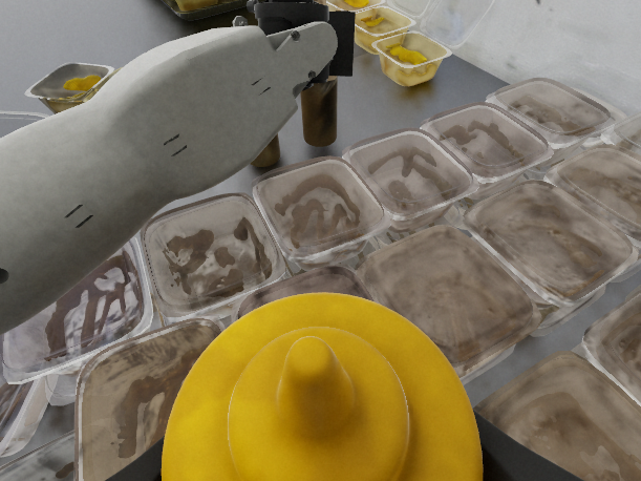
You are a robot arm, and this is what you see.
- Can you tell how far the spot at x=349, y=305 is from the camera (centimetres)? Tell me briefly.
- 8.3 cm.
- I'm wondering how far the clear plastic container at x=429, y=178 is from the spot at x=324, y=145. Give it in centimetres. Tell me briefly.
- Approximately 24.5 cm.
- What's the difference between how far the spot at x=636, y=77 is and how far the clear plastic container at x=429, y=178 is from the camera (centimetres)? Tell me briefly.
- 16.1 cm more distance.
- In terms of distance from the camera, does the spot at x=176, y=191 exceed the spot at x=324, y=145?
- Nope.
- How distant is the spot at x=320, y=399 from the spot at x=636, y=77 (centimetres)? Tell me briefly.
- Best guess: 76.0 cm.
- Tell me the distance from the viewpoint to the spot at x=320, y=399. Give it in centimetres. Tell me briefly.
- Estimated at 4.7 cm.
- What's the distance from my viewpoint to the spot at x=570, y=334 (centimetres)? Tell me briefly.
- 42.7 cm from the camera.
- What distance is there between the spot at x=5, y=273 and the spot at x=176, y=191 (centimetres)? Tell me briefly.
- About 11.3 cm.
